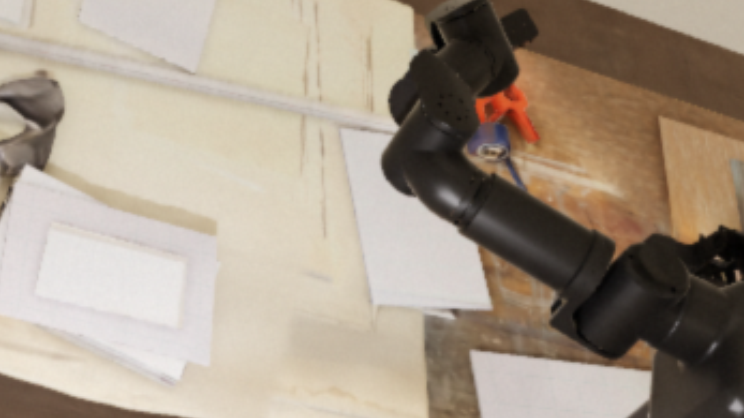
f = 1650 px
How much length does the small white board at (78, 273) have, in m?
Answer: 0.20
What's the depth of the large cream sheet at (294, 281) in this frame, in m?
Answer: 2.37
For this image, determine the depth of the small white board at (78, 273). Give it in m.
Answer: 2.17
